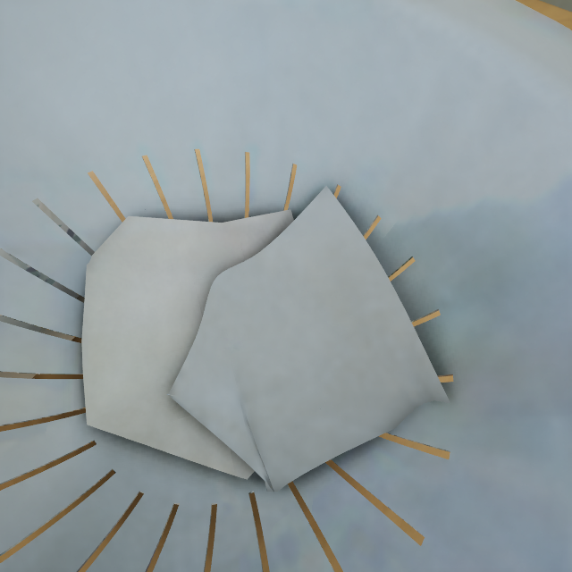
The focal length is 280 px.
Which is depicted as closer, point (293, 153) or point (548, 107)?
point (548, 107)

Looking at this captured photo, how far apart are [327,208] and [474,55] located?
78mm

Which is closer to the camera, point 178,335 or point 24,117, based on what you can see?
point 24,117

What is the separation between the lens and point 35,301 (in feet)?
0.482

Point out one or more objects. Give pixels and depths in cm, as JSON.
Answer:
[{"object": "paper napkin", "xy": [279, 324], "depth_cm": 15.5}]

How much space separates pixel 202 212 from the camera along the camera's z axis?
0.181 meters

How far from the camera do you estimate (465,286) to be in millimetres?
107

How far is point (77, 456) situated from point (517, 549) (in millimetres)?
178

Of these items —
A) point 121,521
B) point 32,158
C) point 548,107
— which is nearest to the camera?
point 548,107

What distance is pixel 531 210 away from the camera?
8.2 cm

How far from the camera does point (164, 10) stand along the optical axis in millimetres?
105

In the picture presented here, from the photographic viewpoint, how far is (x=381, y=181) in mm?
129

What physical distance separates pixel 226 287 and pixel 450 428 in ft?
0.424

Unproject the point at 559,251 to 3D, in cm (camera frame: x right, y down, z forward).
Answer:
(7.5, -0.9, 7.6)

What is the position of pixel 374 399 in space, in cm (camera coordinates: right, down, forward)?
(4.2, 5.4, 13.1)

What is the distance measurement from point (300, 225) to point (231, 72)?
77 mm

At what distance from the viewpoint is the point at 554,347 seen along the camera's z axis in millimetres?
75

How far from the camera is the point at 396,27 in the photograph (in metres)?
0.092
